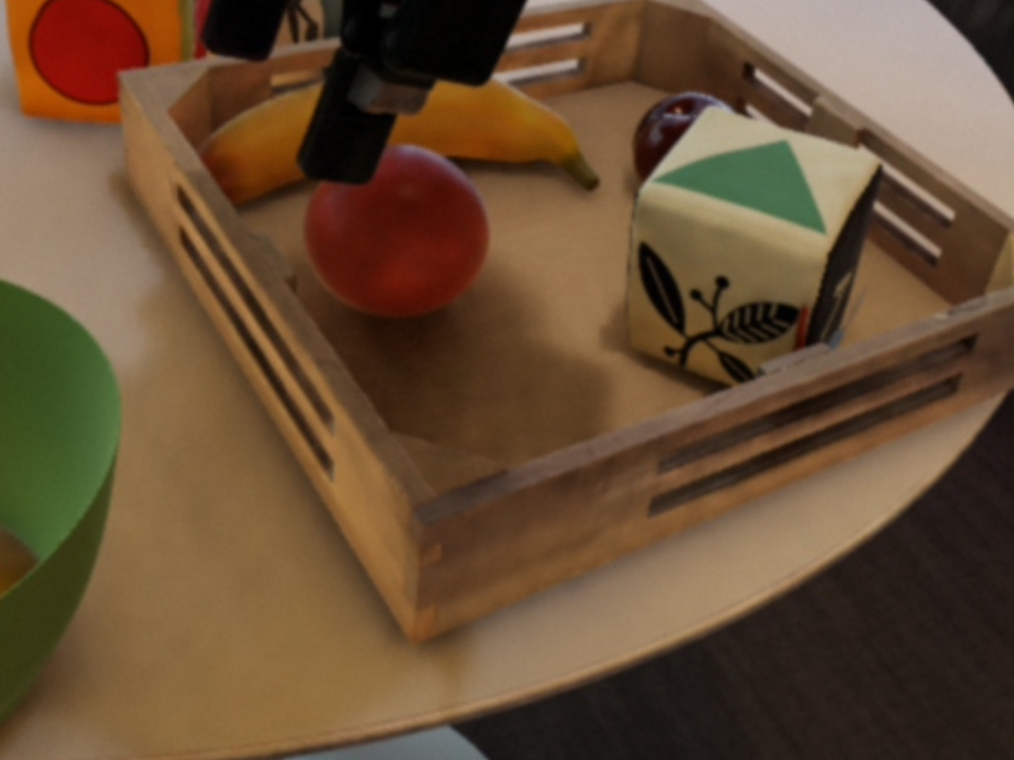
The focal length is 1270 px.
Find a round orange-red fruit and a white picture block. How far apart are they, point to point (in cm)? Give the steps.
Round orange-red fruit: at (442, 238), depth ≈ 46.9 cm
White picture block: at (729, 185), depth ≈ 46.8 cm
Offset across the image ≈ 10.8 cm
Depth offset = 46.9 − 46.8 = 0.1 cm
Total distance = √(offset across the image² + depth offset²) = √(10.8² + 0.1²) = 10.8 cm
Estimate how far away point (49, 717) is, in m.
0.357
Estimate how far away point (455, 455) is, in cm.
38.2
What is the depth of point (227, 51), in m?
0.394
